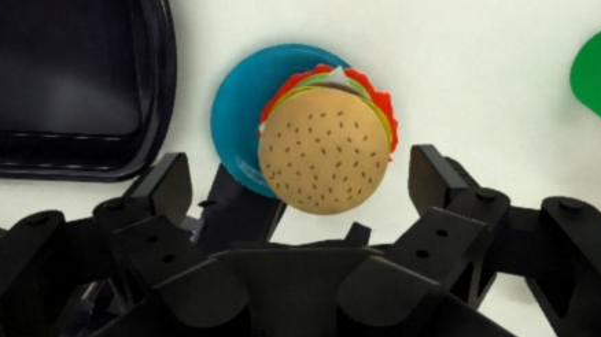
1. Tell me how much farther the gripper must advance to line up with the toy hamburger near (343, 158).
Approximately 25 mm.
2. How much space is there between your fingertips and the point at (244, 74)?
Approximately 94 mm.
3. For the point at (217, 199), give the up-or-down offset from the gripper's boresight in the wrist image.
Down: 69 mm.
